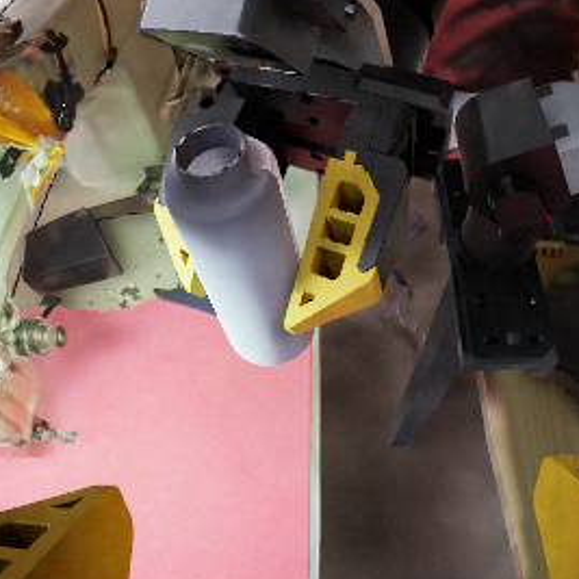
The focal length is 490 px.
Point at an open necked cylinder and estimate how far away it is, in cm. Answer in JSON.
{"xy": [248, 259], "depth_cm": 14.3}
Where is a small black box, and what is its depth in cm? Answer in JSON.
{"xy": [74, 256], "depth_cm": 38.1}
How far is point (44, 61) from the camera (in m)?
0.25
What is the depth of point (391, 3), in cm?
17.0
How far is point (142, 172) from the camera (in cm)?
45.9
